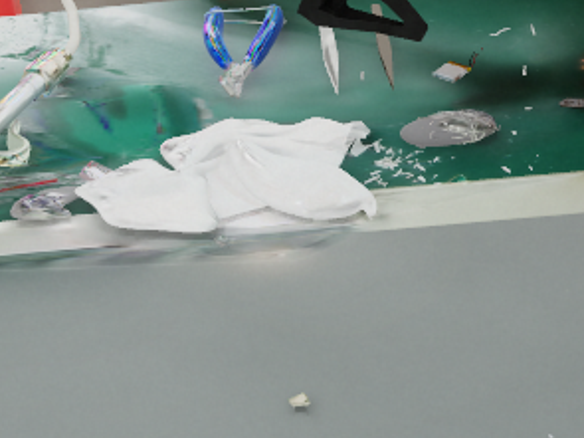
Operator: Estimate how far the blue side cutters @ 228,64 lies from the surface at 167,149 in the physical scene. I need it in metres.
Robot: 0.12 m.
Operator: Depth reading at the white cloth @ 268,165, in metres?
Robot: 1.31 m.
Operator: So how far is the surface at 387,0 from the white cloth @ 268,165, in metres?
Robot: 0.14 m.
